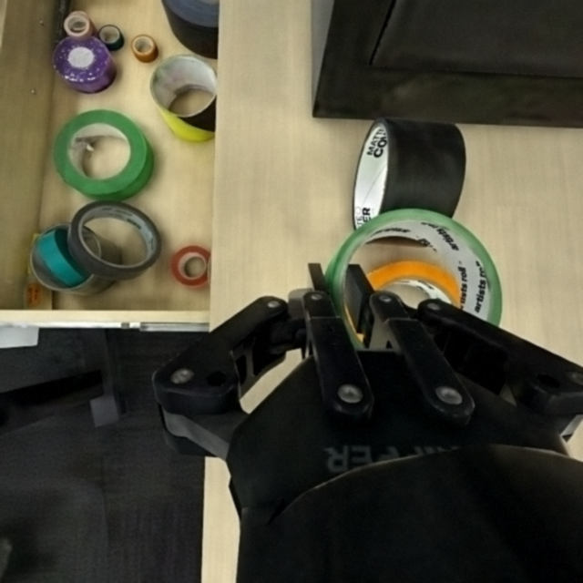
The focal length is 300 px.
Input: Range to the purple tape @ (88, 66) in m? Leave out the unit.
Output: 0.411
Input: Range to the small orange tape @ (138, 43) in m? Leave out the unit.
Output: 0.438
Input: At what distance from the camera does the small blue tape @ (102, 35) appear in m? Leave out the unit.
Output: 0.435
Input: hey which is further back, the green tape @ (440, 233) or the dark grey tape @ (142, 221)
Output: dark grey tape
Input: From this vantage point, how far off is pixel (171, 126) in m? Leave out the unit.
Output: 0.409
